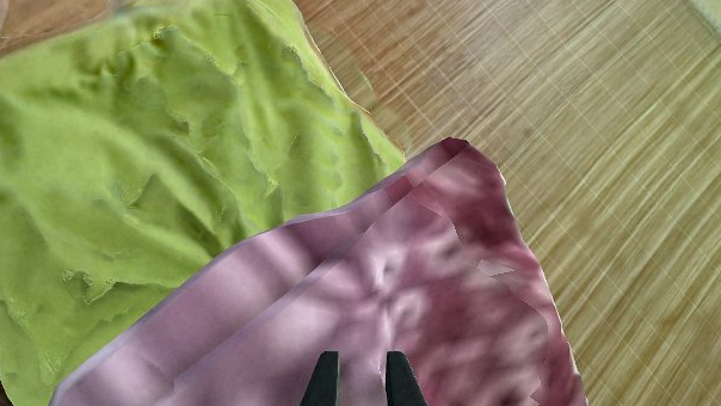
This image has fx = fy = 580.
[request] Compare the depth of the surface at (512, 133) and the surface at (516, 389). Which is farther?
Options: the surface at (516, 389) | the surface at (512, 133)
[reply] the surface at (512, 133)
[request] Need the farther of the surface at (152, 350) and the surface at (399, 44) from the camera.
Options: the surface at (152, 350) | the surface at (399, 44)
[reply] the surface at (399, 44)
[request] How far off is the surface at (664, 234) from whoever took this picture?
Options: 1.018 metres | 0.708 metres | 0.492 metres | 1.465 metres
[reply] 0.708 metres
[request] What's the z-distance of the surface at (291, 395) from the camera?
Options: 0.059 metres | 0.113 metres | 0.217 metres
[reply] 0.113 metres
